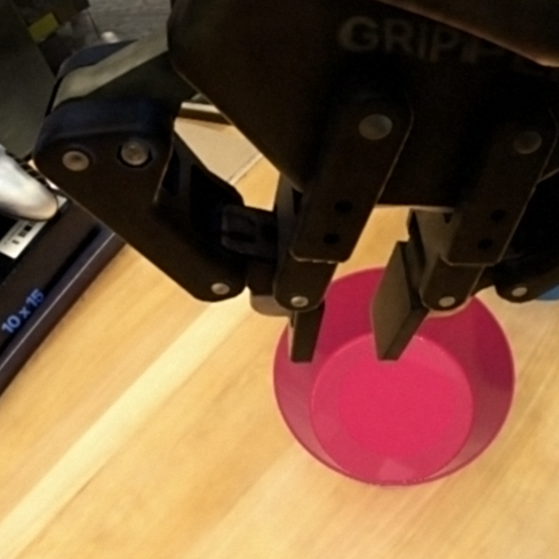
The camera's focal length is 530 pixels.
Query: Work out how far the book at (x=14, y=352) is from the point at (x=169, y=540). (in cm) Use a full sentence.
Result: From the book at (x=14, y=352) to the point at (x=169, y=540) it is 17.4 cm.
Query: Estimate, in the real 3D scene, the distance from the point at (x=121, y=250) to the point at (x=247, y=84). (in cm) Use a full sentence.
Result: A straight line from the point at (x=121, y=250) to the point at (x=247, y=84) would be 34.2 cm long.
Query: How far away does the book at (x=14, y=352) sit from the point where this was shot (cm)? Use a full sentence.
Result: The image puts the book at (x=14, y=352) at a depth of 33.4 cm.
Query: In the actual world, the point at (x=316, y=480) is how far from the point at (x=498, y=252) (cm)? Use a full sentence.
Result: A string stretched from the point at (x=316, y=480) to the point at (x=498, y=252) would measure 20.1 cm.
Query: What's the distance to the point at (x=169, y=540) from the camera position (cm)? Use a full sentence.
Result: The point at (x=169, y=540) appears at a camera distance of 25.8 cm.
